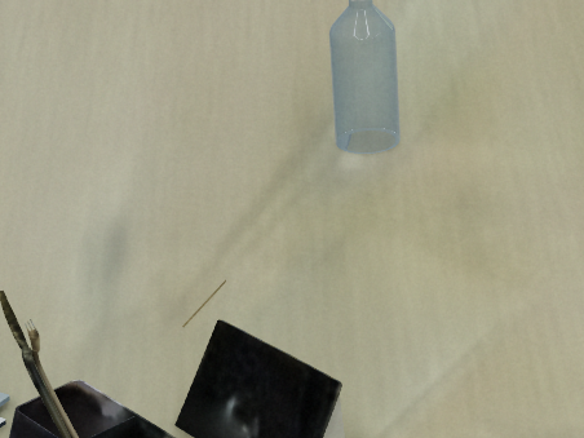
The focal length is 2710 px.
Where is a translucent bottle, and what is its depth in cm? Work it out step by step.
Pixel: (359, 87)
Edge pixels: (332, 78), (397, 75)
Span in pixels = √((397 − 332)² + (78 − 75)²) = 65 px
True span ≈ 9.7 cm
Distance from the camera = focal length × true span ÷ span in pixels = 2710 × 9.7 ÷ 65 = 404.4 cm
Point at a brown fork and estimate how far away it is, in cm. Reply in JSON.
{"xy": [36, 340], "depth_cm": 322.5}
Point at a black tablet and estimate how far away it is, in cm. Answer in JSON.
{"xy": [264, 411], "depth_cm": 324.5}
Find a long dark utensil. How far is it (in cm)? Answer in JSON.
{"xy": [48, 399], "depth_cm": 322.7}
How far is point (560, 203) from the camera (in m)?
3.844
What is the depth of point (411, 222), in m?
3.831
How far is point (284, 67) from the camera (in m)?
4.389
